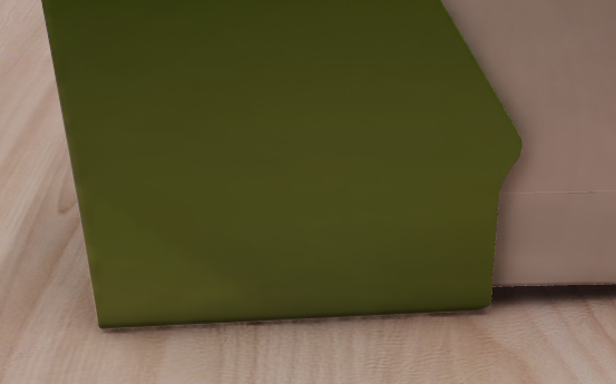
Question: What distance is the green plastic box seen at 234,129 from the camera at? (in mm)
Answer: 481mm

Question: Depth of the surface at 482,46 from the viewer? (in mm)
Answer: 464mm

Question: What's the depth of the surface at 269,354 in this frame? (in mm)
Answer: 495mm

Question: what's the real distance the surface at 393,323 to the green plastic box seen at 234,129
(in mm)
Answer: 88mm

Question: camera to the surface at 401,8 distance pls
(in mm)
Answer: 459mm

